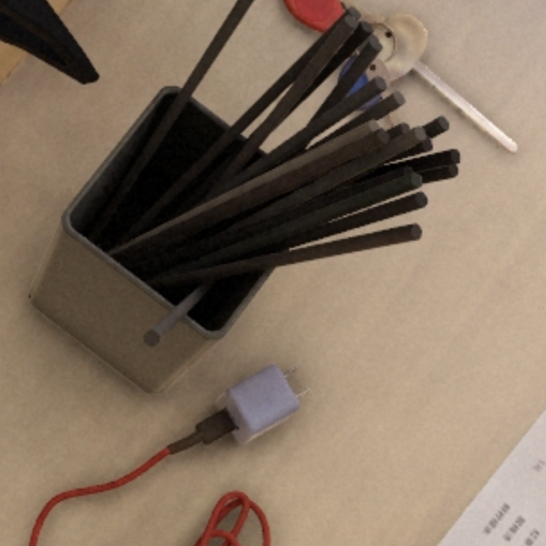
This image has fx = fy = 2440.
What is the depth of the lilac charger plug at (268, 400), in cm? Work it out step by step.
Real size ~ 2.8 cm
Opposite edges: (253, 374), (281, 423)
Size in pixels = sqrt((281 - 253)**2 + (423 - 374)**2) = 56 px
Distance from the camera = focal length * real size / size in pixels = 2440 * 2.8 / 56 = 122.0 cm
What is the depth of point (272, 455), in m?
1.209
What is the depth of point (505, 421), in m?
1.239
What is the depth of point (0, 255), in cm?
121.0
